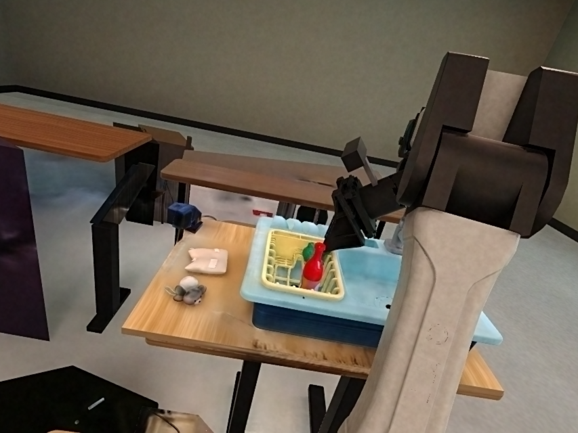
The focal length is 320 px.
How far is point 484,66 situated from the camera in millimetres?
241

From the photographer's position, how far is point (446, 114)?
0.232 meters

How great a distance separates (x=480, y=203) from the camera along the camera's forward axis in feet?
0.738

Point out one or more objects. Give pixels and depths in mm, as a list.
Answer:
- yellow dish rack [286,241]: 619 mm
- blue clamp [180,212]: 653 mm
- red bottle [312,280]: 510 mm

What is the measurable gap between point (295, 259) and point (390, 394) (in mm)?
386

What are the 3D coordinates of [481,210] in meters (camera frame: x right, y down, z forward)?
(0.132, -0.004, 0.227)

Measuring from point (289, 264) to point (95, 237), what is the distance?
0.900 meters

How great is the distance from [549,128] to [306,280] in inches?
14.29

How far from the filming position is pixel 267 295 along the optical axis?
460 millimetres

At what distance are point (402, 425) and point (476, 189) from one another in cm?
16.1

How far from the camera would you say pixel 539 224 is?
0.219m

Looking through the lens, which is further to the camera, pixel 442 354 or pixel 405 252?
pixel 405 252

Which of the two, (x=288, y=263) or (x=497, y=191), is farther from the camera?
(x=288, y=263)

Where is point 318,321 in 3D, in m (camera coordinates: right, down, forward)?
(0.046, 0.161, 0.496)

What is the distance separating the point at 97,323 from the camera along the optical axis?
1252mm

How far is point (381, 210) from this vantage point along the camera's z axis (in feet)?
1.665

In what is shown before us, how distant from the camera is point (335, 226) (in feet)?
1.778

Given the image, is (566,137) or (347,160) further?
(347,160)
